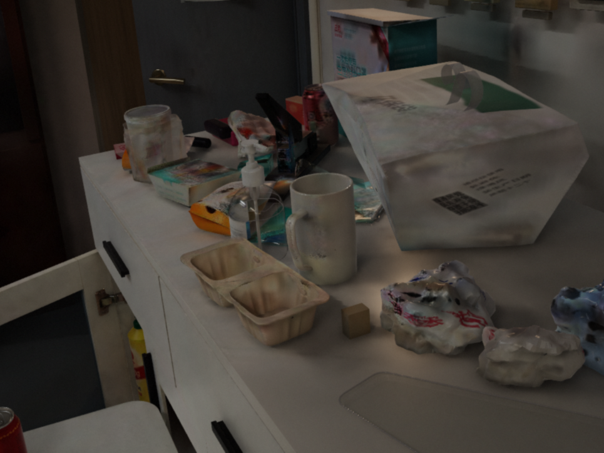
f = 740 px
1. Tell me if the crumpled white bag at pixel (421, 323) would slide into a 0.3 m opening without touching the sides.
yep
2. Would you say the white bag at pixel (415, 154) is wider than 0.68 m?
nope
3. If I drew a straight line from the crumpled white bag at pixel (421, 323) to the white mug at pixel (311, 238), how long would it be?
About 0.207 m, straight-line.
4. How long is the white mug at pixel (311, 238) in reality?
My estimate is 0.143 m.
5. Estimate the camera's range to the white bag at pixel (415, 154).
Looks like 0.884 m.
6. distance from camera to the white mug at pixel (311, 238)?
The camera is 0.900 m from the white mug at pixel (311, 238).
